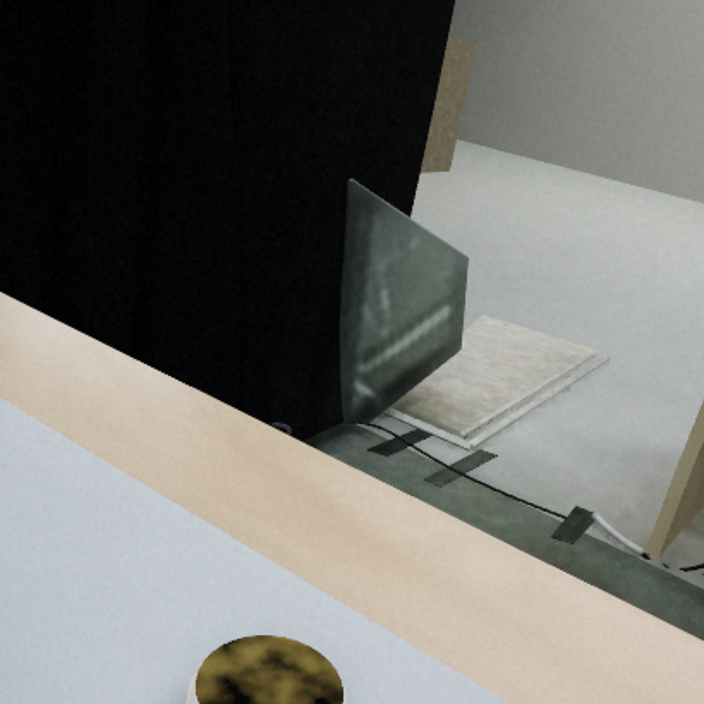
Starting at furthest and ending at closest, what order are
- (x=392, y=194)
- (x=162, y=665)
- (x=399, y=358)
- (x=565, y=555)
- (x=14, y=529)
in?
(x=399, y=358), (x=392, y=194), (x=565, y=555), (x=14, y=529), (x=162, y=665)

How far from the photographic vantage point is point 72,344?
0.415 m

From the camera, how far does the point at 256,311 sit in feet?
5.119

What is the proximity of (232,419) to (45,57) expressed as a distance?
126.3 centimetres

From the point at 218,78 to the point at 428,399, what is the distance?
32.11 inches

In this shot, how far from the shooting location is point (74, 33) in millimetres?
1466

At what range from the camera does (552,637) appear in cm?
26.1

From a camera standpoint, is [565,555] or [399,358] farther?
[399,358]

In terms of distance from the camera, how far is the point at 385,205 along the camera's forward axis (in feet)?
4.714

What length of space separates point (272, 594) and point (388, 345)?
140.6cm

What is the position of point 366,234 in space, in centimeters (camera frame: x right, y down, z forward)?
(2.5, -20.0, 144.6)

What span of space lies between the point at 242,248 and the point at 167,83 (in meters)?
0.304

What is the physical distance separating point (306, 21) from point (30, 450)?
4.029ft

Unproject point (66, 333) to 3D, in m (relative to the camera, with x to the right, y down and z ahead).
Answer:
(-0.146, -0.009, 0.425)

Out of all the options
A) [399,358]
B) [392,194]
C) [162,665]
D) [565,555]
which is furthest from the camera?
[399,358]

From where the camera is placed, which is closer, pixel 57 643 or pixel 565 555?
pixel 57 643

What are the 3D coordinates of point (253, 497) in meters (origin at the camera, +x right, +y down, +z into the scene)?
(-0.038, 0.055, 0.310)

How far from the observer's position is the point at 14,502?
0.819 feet

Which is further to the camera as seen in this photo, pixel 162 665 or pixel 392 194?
pixel 392 194

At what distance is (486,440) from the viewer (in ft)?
5.651

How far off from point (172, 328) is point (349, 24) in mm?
640

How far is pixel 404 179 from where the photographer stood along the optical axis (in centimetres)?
155.1

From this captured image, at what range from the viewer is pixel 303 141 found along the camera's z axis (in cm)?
142.4
